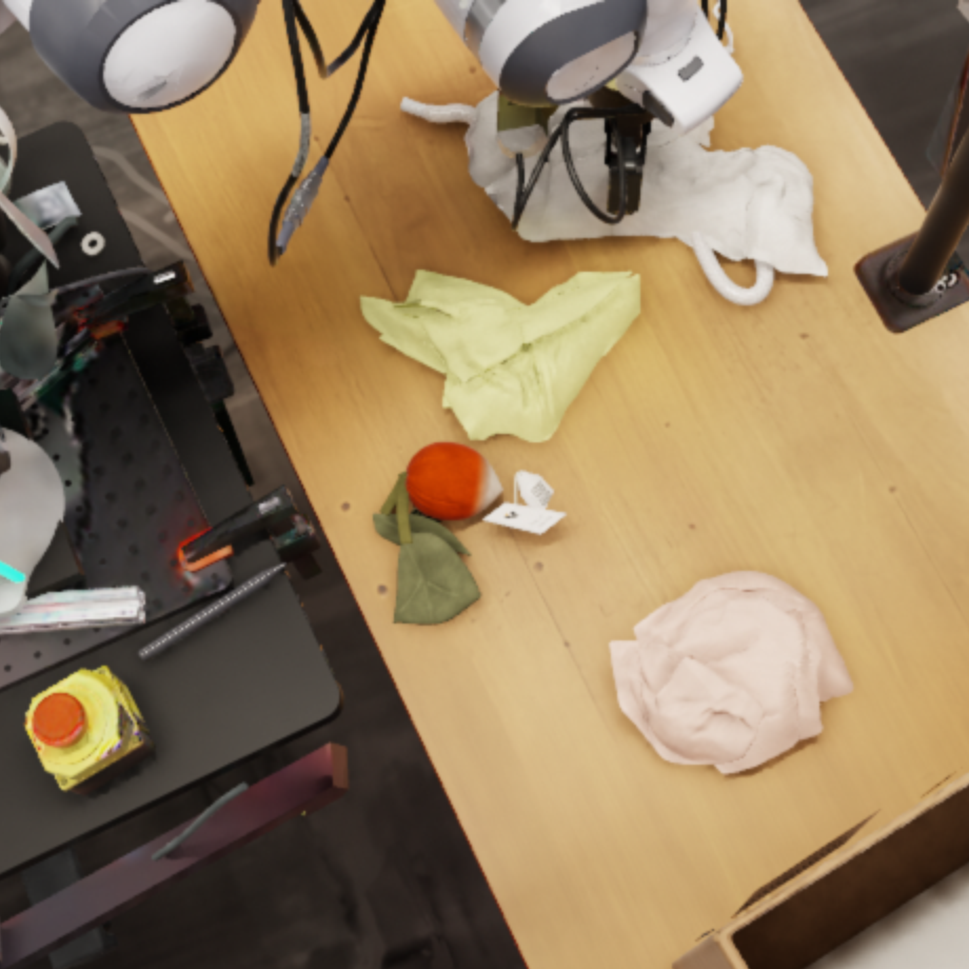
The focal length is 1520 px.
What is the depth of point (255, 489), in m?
2.214
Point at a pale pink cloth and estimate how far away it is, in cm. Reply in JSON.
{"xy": [744, 656], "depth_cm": 119.8}
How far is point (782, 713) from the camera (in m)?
1.194
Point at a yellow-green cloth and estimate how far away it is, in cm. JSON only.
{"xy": [491, 394], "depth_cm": 127.0}
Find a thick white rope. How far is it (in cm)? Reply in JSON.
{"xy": [698, 243], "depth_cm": 131.6}
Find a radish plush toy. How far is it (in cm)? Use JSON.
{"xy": [439, 586], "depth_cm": 126.0}
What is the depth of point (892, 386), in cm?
129.6
